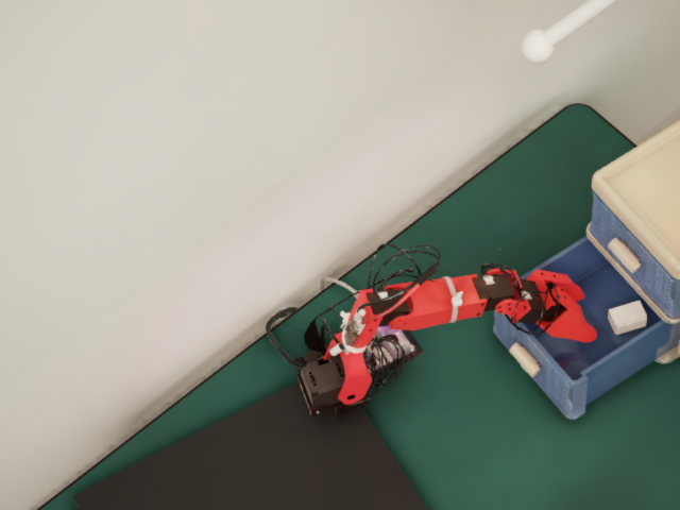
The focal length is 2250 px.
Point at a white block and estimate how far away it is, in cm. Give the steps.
Pixel: (633, 315)
Edge pixels: (610, 323), (644, 312)
Size in the image = √((644 - 610)² + (323 - 312)²) = 36 px
Actual size ≈ 3.4 cm
Distance from the camera = focal length · actual size / size in the image = 2250 · 3.4 / 36 = 212.5 cm
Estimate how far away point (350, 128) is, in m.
2.001
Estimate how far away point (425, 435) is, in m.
2.063
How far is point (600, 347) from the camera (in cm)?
209.2
